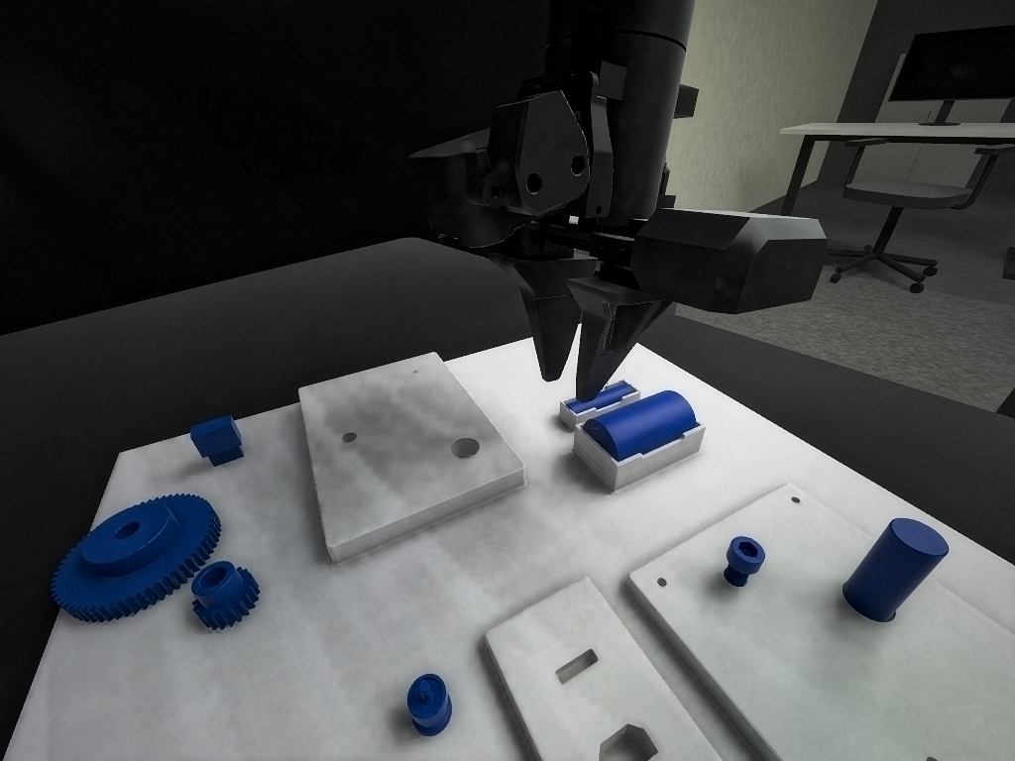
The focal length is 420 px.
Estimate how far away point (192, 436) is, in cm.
24.2
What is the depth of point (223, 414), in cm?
31.3
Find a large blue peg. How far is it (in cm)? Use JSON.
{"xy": [883, 580], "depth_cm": 15.4}
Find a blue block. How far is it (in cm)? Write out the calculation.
Position in the image: (216, 441)
Edges: (210, 421), (224, 463)
Size in pixels = sqrt((224 - 210)^2 + (463 - 421)^2) = 44 px
Real size ≈ 2.8 cm
Depth = focal length * real size / size in pixels = 420 * 2.8 / 44 = 26.7 cm
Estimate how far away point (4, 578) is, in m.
0.21
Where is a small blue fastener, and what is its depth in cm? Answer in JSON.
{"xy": [747, 558], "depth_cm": 16.6}
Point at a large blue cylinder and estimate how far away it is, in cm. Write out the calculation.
Position in the image: (663, 417)
Edges: (598, 443), (691, 407)
Size in pixels = sqrt((691 - 598)^2 + (443 - 407)^2) = 100 px
Real size ≈ 6.0 cm
Depth = focal length * real size / size in pixels = 420 * 6.0 / 100 = 25.2 cm
